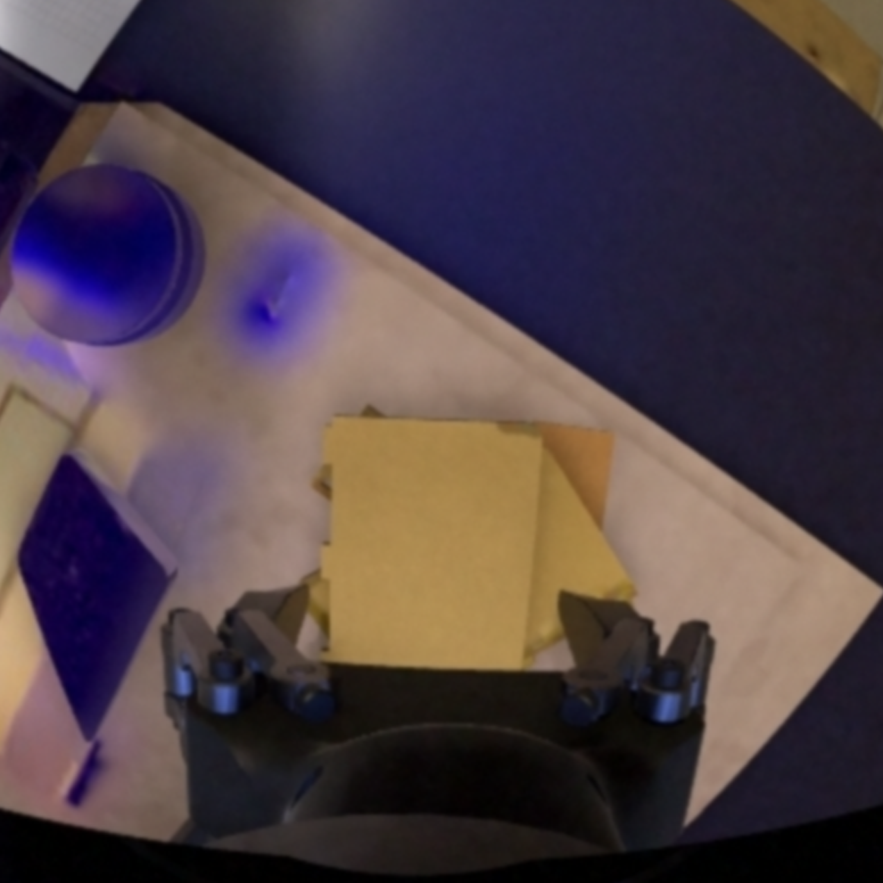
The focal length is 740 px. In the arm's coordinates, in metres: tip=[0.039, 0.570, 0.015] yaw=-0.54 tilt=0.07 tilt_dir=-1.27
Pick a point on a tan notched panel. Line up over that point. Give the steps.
Tan notched panel: pixel (413, 547)
Going straight down, the gripper lands at: (430, 580)
Gap right in the image: about -0.006 m
Gap up in the image: about 0.013 m
Image right, in the arm's axes = (cos(yaw), sin(yaw)) = (cos(-0.54), sin(-0.54)) = (0.858, -0.514)
Image up, in the arm's axes = (-sin(yaw), cos(yaw)) = (0.514, 0.858)
Move = gap right * image right + gap up * image up = -0.006 * (0.858, -0.514) + 0.013 * (0.514, 0.858) = (0.002, 0.014) m
Target = tip + move = (0.039, 0.570) + (0.002, 0.014) = (0.041, 0.584) m
Length of the move = sqrt(0.002^2 + 0.014^2) = 0.014 m
Lined up before moving (within 0.02 m)? 0.014 < 0.02, so yes
